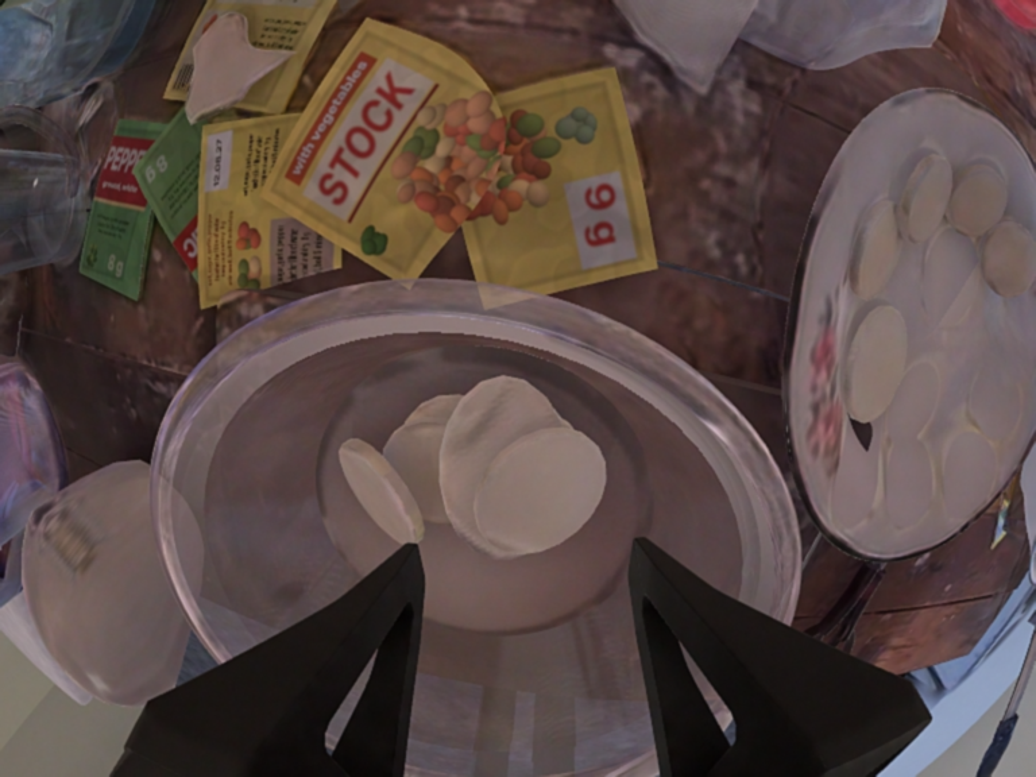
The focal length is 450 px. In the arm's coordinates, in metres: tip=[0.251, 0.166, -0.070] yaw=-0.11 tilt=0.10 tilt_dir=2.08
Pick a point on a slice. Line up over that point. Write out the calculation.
Slice: at (878, 332)
Where the gripper would land: (529, 506)
Offset right in the image ≈ 0.148 m
Offset up in the image ≈ 0.047 m
Image right, in the arm's axes = (cos(yaw), sin(yaw)) = (cos(-0.11), sin(-0.11)) = (0.994, -0.110)
Image up, in the arm's axes = (-sin(yaw), cos(yaw)) = (0.110, 0.994)
Move = offset right * image right + offset up * image up = 0.148 * (0.994, -0.110) + 0.047 * (0.110, 0.994) = (0.152, 0.030) m
Goal = tip + move = (0.251, 0.166) + (0.152, 0.030) = (0.403, 0.196) m
Length of the move = sqrt(0.152^2 + 0.030^2) = 0.155 m
Lined up before moving (within 0.02 m)? 0.155 >= 0.02, so no
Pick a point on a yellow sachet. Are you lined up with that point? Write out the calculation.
Yellow sachet: at (271, 244)
Where the gripper would land: (529, 506)
Offset right in the image ≈ -0.106 m
Offset up in the image ≈ 0.084 m
Image right, in the arm's axes = (cos(yaw), sin(yaw)) = (cos(-0.11), sin(-0.11)) = (0.994, -0.110)
Image up, in the arm's axes = (-sin(yaw), cos(yaw)) = (0.110, 0.994)
Move = offset right * image right + offset up * image up = -0.106 * (0.994, -0.110) + 0.084 * (0.110, 0.994) = (-0.096, 0.095) m
Goal = tip + move = (0.251, 0.166) + (-0.096, 0.095) = (0.155, 0.261) m
Length of the move = sqrt((-0.096)^2 + 0.095^2) = 0.135 m
Lined up (within 0.02 m)? 0.135 >= 0.02, so no
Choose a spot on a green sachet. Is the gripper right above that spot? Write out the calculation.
Green sachet: at (177, 200)
Where the gripper would land: (529, 506)
Offset right in the image ≈ -0.163 m
Offset up in the image ≈ 0.115 m
Image right, in the arm's axes = (cos(yaw), sin(yaw)) = (cos(-0.11), sin(-0.11)) = (0.994, -0.110)
Image up, in the arm's axes = (-sin(yaw), cos(yaw)) = (0.110, 0.994)
Move = offset right * image right + offset up * image up = -0.163 * (0.994, -0.110) + 0.115 * (0.110, 0.994) = (-0.149, 0.132) m
Goal = tip + move = (0.251, 0.166) + (-0.149, 0.132) = (0.102, 0.298) m
Length of the move = sqrt((-0.149)^2 + 0.132^2) = 0.199 m
Lined up (within 0.02 m)? 0.199 >= 0.02, so no
